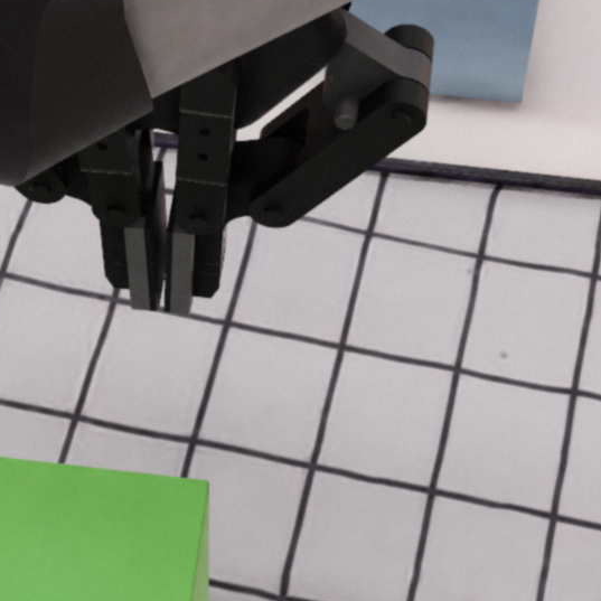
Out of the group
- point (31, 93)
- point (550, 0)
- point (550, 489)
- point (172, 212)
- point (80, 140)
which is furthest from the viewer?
point (550, 0)

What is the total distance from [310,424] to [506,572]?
0.079 metres

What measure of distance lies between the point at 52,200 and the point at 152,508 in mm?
79

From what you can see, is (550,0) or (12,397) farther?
(550,0)

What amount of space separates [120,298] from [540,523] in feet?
0.515

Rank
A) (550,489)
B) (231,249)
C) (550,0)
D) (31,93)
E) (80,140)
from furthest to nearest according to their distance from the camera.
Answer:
1. (550,0)
2. (231,249)
3. (550,489)
4. (80,140)
5. (31,93)

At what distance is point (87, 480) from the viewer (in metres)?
0.546

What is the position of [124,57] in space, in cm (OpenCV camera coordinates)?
(-2.2, -3.0, 28.1)

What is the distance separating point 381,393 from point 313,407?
0.023 meters

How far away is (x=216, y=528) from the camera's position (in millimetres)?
700

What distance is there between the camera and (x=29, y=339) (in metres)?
0.740

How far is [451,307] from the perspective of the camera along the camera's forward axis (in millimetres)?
752

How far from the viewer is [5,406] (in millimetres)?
724

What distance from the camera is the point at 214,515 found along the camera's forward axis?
2.305ft

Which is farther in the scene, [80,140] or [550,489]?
[550,489]

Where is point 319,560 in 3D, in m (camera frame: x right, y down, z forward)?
(0.006, 0.079, 0.695)

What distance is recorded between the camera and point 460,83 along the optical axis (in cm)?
79.9

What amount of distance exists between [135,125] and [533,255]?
26.5 cm

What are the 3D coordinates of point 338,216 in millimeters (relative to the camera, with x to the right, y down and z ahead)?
(13, -29, 774)

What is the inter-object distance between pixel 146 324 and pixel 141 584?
0.734 feet

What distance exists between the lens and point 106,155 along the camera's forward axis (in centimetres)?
53.0

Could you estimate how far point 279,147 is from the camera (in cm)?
55.3
